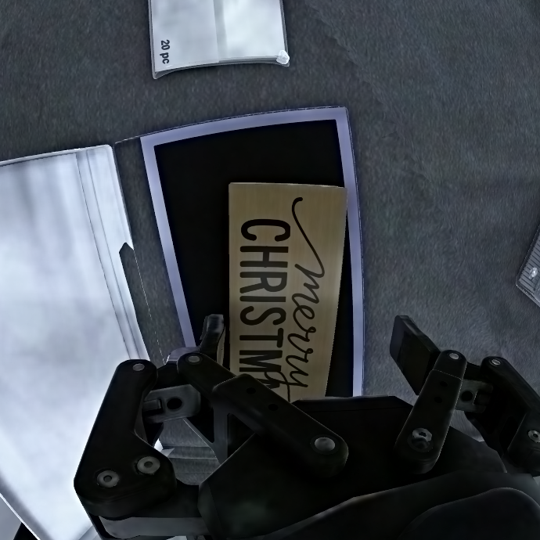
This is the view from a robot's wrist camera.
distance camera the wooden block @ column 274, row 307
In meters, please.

around 0.160 m

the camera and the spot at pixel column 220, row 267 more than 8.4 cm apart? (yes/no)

yes

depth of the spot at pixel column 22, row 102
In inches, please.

around 5.7 in

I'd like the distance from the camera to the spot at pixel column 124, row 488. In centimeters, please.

around 5.8 cm

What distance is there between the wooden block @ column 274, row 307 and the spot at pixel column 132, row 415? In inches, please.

around 3.5 in

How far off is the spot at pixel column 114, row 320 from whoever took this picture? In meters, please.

around 0.170 m

